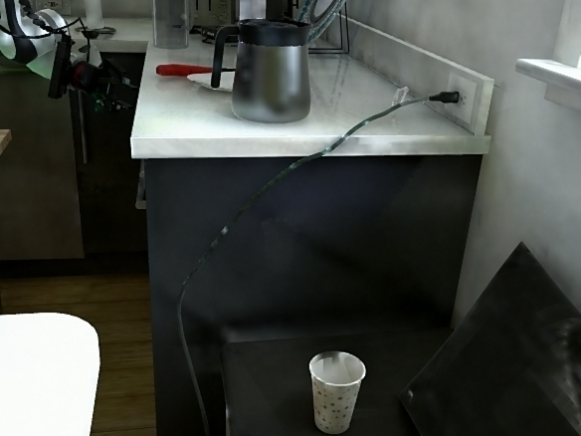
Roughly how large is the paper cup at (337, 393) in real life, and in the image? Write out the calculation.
Physical size ≈ 13.3 cm
Edge pixels: (337, 351), (337, 434)
Size in pixels = 434 − 351 = 83 px
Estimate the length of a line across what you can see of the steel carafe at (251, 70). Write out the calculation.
Physical size ≈ 18.2 cm
Edge pixels: (211, 70), (309, 71)
Size in pixels = √((309 − 211)² + (71 − 70)²) = 98 px
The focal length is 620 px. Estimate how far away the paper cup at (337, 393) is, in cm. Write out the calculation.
Distance from the camera = focal length × physical size / size in pixels = 620 × 13.3 / 83 = 99.3 cm
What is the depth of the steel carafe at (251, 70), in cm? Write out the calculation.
Distance from the camera = focal length × physical size / size in pixels = 620 × 18.2 / 98 = 115.1 cm
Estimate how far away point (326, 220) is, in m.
1.20
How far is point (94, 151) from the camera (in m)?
2.17
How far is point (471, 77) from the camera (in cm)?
116.5
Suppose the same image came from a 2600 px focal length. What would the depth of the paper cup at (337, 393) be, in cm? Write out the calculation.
Distance from the camera = focal length × physical size / size in pixels = 2600 × 13.3 / 83 = 416.6 cm
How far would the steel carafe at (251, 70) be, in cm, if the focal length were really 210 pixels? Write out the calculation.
Distance from the camera = focal length × physical size / size in pixels = 210 × 18.2 / 98 = 39.0 cm
